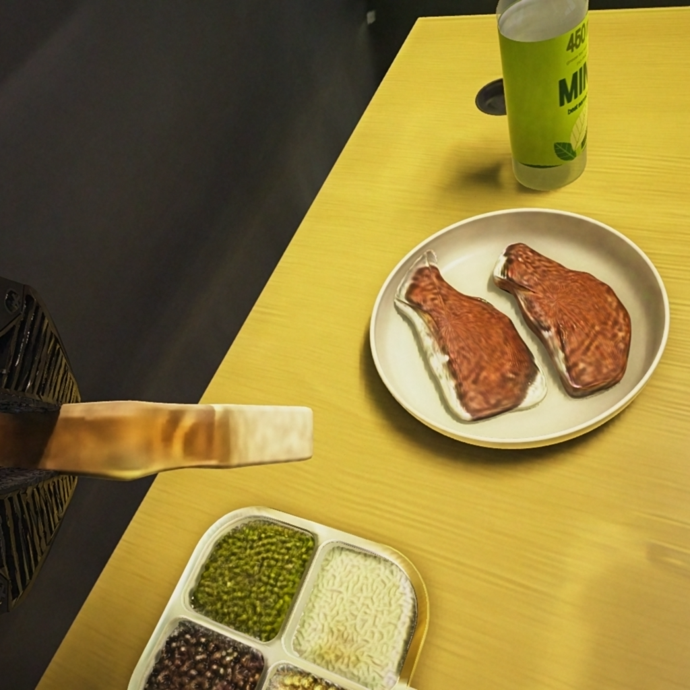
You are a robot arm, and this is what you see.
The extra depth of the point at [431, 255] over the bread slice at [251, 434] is 14 inches.
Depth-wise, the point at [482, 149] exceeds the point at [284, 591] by 8 inches.
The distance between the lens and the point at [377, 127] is 28 inches.
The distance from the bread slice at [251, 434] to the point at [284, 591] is 11 inches.
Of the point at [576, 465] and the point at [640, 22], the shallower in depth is the point at [576, 465].
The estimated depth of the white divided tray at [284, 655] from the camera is 16 inches.
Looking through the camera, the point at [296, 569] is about 17 inches away.
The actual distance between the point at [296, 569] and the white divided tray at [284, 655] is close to 2 inches.
